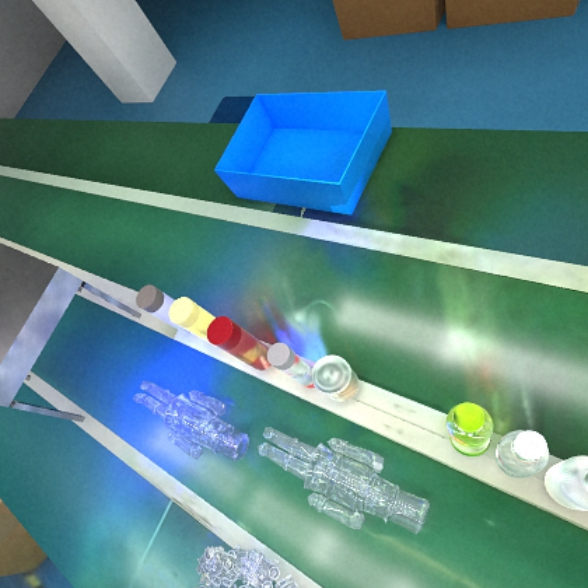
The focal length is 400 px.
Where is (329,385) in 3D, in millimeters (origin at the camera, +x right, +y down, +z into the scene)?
(64, 178, 752)

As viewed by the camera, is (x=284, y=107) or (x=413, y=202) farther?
(x=284, y=107)

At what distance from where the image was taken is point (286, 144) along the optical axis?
1.226 meters

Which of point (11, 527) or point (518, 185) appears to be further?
point (11, 527)

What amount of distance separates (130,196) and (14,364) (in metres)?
0.761

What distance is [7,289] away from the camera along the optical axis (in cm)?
96.3

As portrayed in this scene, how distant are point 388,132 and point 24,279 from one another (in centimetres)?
99.2

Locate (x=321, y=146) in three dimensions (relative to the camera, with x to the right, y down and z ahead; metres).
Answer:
(0.067, -0.406, 1.167)

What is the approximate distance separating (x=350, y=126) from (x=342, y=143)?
4.7 centimetres

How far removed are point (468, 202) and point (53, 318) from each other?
1.000m

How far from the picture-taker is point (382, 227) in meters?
0.975

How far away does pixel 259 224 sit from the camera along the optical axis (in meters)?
1.127

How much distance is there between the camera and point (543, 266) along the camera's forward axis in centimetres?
79.8

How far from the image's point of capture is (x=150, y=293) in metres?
0.912

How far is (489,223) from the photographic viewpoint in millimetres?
882

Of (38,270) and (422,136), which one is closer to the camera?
(38,270)

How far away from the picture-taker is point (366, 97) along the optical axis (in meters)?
1.032
